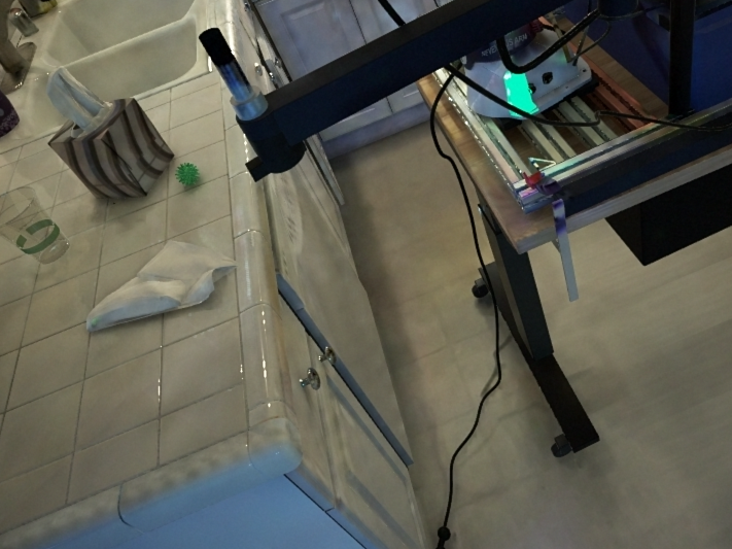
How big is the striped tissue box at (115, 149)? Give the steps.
Actual span: about 16.1 cm
Edge pixels: (80, 181), (150, 119)
Apparent span = sqrt((150 - 80)^2 + (181 - 119)^2) = 94 px
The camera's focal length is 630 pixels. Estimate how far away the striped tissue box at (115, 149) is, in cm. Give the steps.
Depth = focal length * actual span / apparent span = 630 * 16.1 / 94 = 107.9 cm
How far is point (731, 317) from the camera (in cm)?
170.8
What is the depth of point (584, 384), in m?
1.679
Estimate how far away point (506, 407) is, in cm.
168.8
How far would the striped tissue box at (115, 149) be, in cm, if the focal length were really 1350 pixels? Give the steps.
Depth = focal length * actual span / apparent span = 1350 * 16.1 / 94 = 231.2 cm
